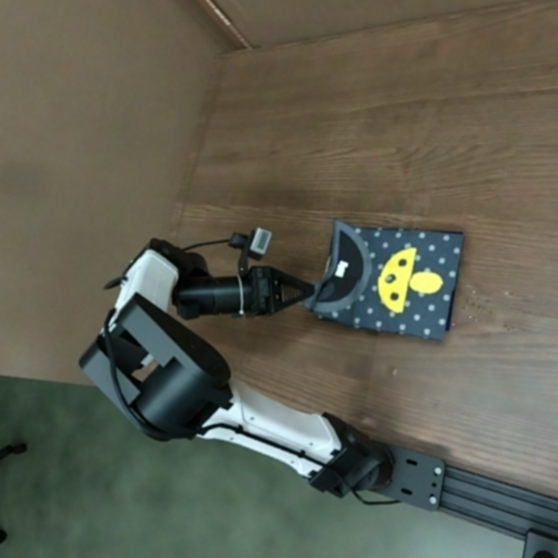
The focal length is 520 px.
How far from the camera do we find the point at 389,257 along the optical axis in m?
0.82

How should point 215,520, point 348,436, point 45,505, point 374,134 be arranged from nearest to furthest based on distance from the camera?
point 348,436 → point 374,134 → point 215,520 → point 45,505

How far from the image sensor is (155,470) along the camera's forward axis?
1.92m

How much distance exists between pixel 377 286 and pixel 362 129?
0.32 metres

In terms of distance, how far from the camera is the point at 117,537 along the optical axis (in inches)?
75.99

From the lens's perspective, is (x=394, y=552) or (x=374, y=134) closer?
(x=374, y=134)

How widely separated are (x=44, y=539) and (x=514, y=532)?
2.07m

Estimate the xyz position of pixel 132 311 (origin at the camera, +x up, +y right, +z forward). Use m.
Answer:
(-0.031, -0.139, 0.498)

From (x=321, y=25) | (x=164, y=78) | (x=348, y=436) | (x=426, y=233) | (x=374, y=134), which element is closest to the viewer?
(x=348, y=436)

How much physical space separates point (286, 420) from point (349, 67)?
71.2cm

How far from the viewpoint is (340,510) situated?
5.033 ft

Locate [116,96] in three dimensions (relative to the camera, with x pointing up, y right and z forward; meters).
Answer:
(0.351, -0.311, 1.005)

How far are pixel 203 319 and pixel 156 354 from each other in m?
0.54

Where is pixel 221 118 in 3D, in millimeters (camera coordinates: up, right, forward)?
(353, -127, 1156)

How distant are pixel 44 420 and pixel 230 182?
1751 millimetres

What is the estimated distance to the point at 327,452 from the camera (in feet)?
2.08

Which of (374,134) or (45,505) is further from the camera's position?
(45,505)

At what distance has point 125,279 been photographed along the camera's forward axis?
63.3 centimetres

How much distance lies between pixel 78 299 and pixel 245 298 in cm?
39.1

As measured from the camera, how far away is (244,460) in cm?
174.1

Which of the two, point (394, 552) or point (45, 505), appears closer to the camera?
point (394, 552)

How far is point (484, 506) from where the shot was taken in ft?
2.23

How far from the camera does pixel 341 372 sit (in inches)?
33.60
